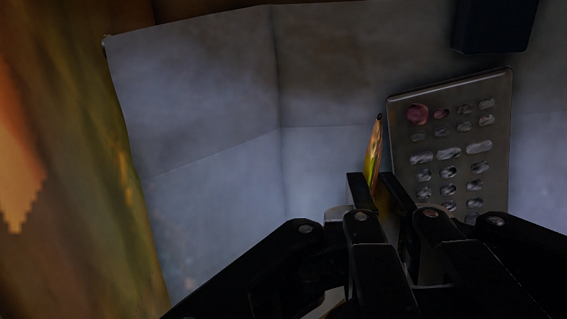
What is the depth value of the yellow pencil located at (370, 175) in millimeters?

157

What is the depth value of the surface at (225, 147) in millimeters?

164

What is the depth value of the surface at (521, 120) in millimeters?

177

